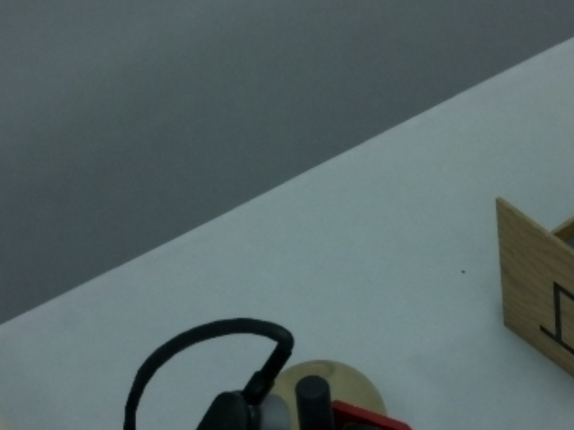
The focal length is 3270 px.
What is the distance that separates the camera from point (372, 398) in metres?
1.60

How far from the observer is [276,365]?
1.32 m

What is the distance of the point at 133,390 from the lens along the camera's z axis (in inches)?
53.63

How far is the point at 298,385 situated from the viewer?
1391 millimetres
